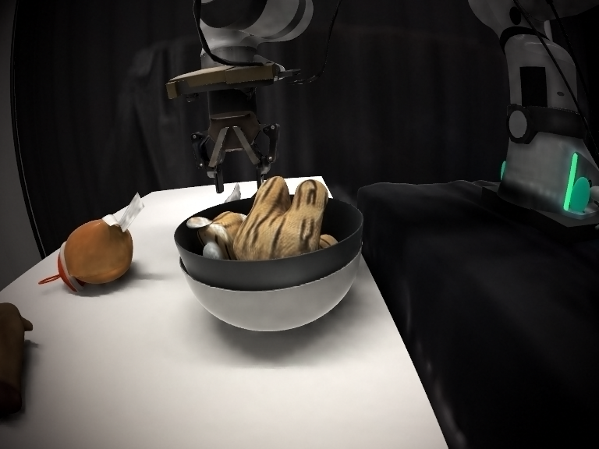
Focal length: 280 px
Q: How far into the scene is the grey bowl seen at (286, 313), counting from the camera?
A: Roughly 19.7 centimeters.
Q: Measured from the camera, is point (17, 159) farther than point (38, 46)? (yes/no)
A: Yes.
Q: which one closer to camera, point (314, 22) or point (266, 384)?
A: Point (266, 384).
Q: How far is point (314, 22) to point (334, 409)?
A: Roughly 118.3 centimeters.
Q: For point (131, 114) and point (334, 409), how much farther from the camera is the first?
A: Roughly 85.7 centimeters.
Q: how far apart the grey bowl seen at (286, 313) and point (131, 114)
A: Roughly 121.8 centimeters.
